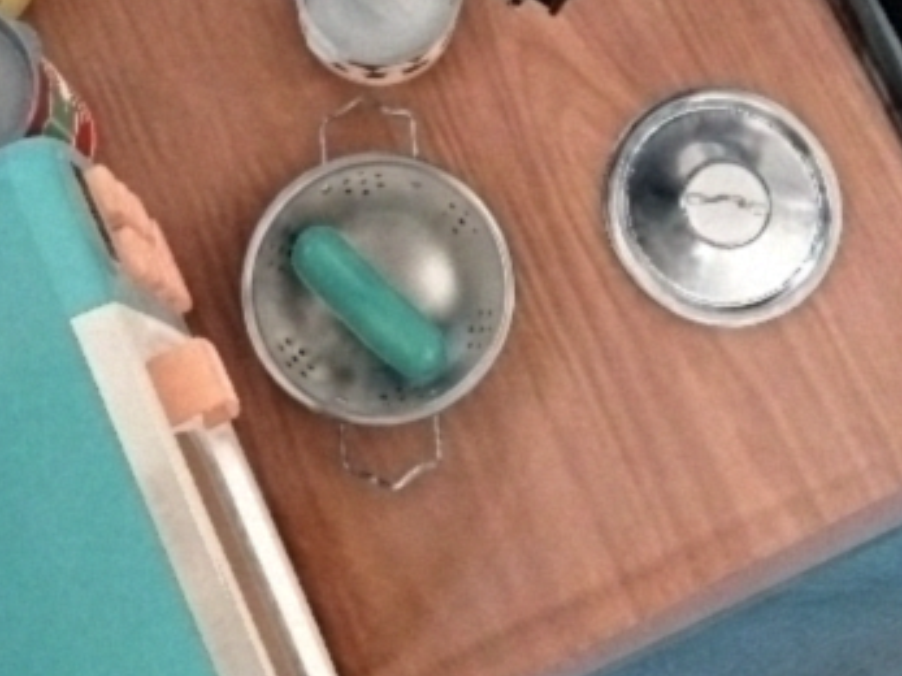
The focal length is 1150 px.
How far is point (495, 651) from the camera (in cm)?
43.5
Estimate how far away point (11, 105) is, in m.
0.391
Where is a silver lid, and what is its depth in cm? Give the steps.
Location: (723, 196)
Opposite edges: (721, 86), (721, 326)
Apparent size = 326 - 86 = 240 px
Physical size ≈ 10.0 cm
Distance from the camera = focal length × physical size / apparent size = 1150 × 10.0 / 240 = 47.9 cm
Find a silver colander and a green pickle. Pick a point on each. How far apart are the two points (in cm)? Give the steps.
Silver colander: at (271, 297), depth ≈ 43.2 cm
Green pickle: at (352, 271), depth ≈ 42.7 cm
Offset in the image plane ≈ 3.2 cm
Depth offset = 43.2 - 42.7 = 0.5 cm
Straight-line distance = √(offset in the image plane² + depth offset²) = √(3.2² + 0.5²) = 3.2 cm
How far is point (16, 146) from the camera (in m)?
0.322
